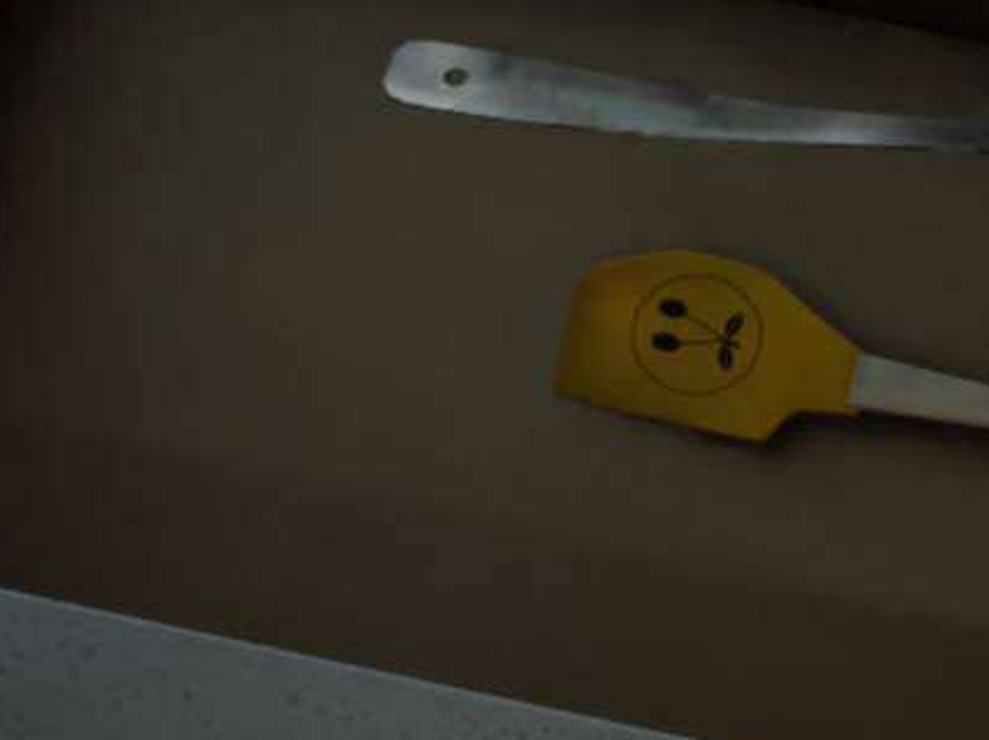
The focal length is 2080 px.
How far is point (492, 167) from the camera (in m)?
0.777
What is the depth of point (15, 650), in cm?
55.7
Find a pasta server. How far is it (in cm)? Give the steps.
Location: (496, 86)
Opposite edges: (388, 69), (976, 153)
Size in the image = √((976 - 388)² + (153 - 69)²) = 594 px
Real size ≈ 19.2 cm
Distance = focal length · real size / size in the image = 2080 · 19.2 / 594 = 67.2 cm
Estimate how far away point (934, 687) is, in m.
0.731
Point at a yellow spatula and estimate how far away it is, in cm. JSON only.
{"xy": [670, 365], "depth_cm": 75.3}
